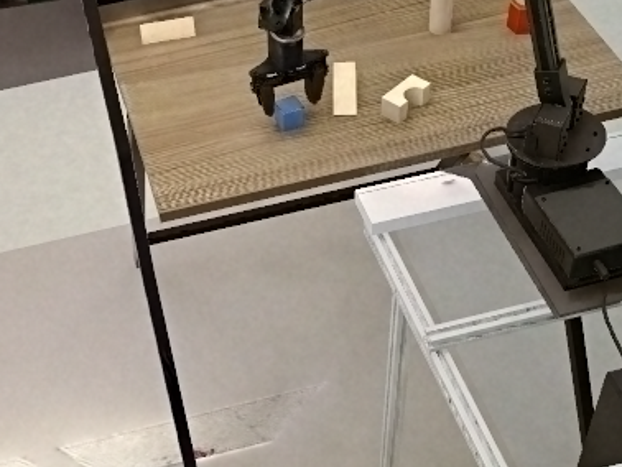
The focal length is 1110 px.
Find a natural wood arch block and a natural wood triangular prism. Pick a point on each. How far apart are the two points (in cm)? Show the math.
Natural wood arch block: pixel (399, 104), depth ≈ 137.5 cm
Natural wood triangular prism: pixel (147, 33), depth ≈ 155.2 cm
Gap in the image plane ≈ 34.4 cm
Depth gap = 155.2 - 137.5 = 17.7 cm
Total distance = sqrt(gap in the image plane^2 + depth gap^2) = sqrt(34.4^2 + 17.7^2) = 38.7 cm
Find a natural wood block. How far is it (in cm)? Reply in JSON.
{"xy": [343, 107], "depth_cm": 141.7}
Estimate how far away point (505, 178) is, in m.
1.277
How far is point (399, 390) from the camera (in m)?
1.388
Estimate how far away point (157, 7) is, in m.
1.612
